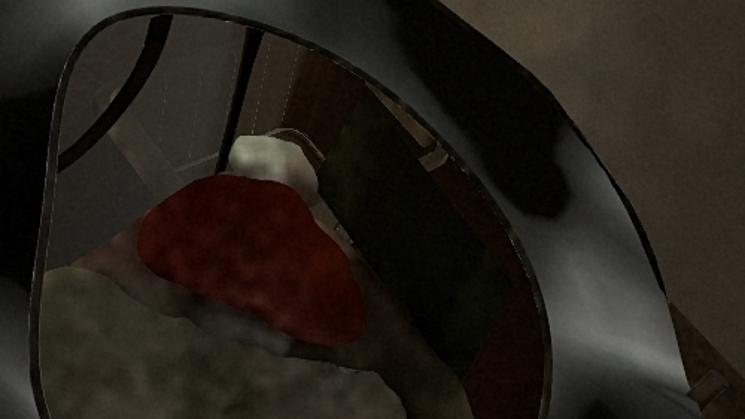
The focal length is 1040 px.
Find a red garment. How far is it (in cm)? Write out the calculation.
Pixel: (233, 245)
Opposite edges: (160, 202), (360, 293)
Size in the image = √((360 - 160)² + (293 - 202)²) = 220 px
True size ≈ 12.6 cm
Depth = focal length · true size / size in the image = 1040 · 12.6 / 220 = 59.6 cm
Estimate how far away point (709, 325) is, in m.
1.007
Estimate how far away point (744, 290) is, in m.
0.946
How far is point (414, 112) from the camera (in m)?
0.502
